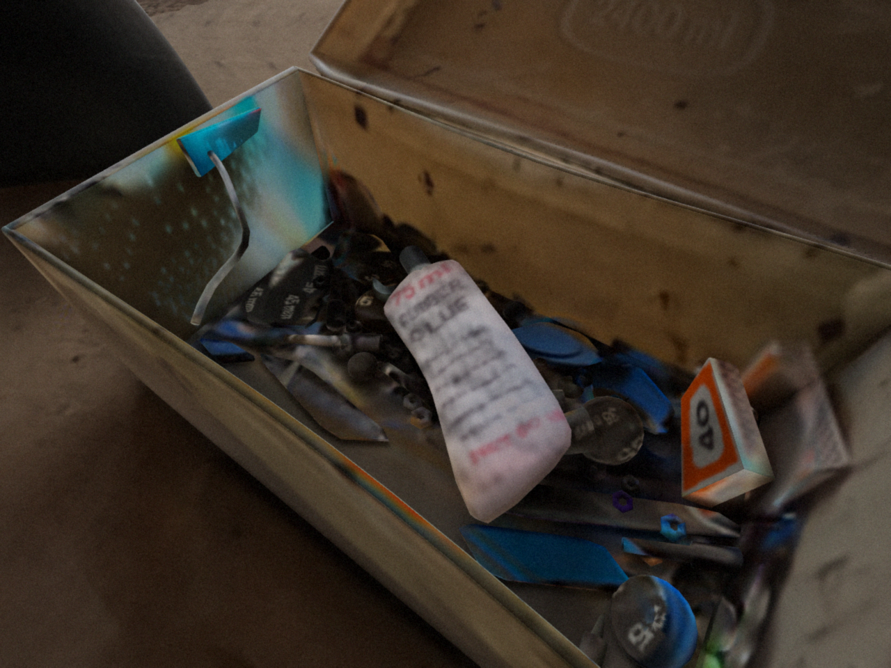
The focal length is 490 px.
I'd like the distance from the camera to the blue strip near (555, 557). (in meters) 0.207 m.
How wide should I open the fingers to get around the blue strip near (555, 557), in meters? 0.021 m.
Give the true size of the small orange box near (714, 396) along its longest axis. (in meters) 0.057 m.
